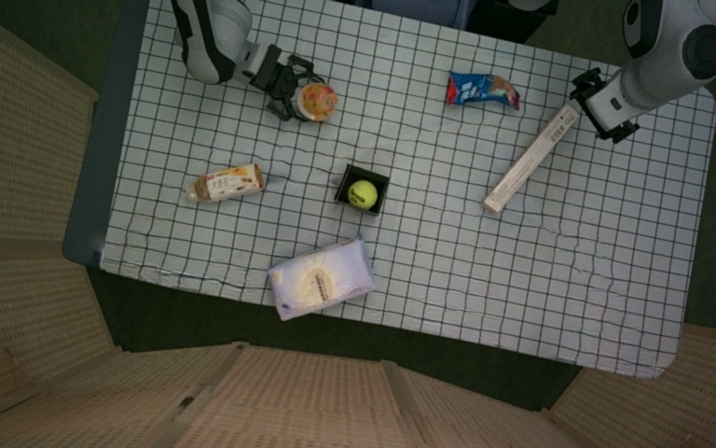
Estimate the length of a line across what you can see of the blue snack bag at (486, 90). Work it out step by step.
True size ≈ 17.3 cm
Edge pixels: (450, 87), (519, 93)
Size in pixels = √((519 − 450)² + (93 − 87)²) = 69 px
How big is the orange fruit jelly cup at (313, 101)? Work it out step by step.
True size ≈ 9.4 cm
Edge pixels: (297, 101), (338, 101)
Size in pixels = 338 − 297 = 41 px
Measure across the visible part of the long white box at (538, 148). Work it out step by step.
True size ≈ 31.9 cm
Edge pixels: (487, 209), (572, 109)
Size in pixels = √((572 − 487)² + (209 − 109)²) = 131 px
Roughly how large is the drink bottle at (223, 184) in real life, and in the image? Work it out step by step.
True size ≈ 15.3 cm
Edge pixels: (195, 191), (261, 176)
Size in pixels = √((261 − 195)² + (191 − 176)²) = 68 px
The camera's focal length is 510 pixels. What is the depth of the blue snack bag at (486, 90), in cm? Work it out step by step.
Distance from the camera = focal length × true size / size in pixels = 510 × 17.3 / 69 = 127.9 cm
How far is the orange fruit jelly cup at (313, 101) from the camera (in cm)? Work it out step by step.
Distance from the camera = focal length × true size / size in pixels = 510 × 9.4 / 41 = 116.9 cm
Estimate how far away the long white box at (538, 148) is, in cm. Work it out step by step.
Distance from the camera = focal length × true size / size in pixels = 510 × 31.9 / 131 = 124.2 cm
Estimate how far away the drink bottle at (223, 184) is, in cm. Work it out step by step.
Distance from the camera = focal length × true size / size in pixels = 510 × 15.3 / 68 = 114.8 cm
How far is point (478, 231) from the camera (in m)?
1.241
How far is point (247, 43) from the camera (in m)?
1.097
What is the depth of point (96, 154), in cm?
120.5
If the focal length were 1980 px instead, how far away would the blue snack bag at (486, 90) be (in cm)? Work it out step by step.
Distance from the camera = focal length × true size / size in pixels = 1980 × 17.3 / 69 = 496.4 cm
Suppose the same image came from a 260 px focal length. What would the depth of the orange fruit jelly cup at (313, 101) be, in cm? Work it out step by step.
Distance from the camera = focal length × true size / size in pixels = 260 × 9.4 / 41 = 59.6 cm
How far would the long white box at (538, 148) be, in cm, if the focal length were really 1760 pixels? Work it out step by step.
Distance from the camera = focal length × true size / size in pixels = 1760 × 31.9 / 131 = 428.6 cm
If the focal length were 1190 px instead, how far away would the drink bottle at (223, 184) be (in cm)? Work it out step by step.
Distance from the camera = focal length × true size / size in pixels = 1190 × 15.3 / 68 = 267.8 cm
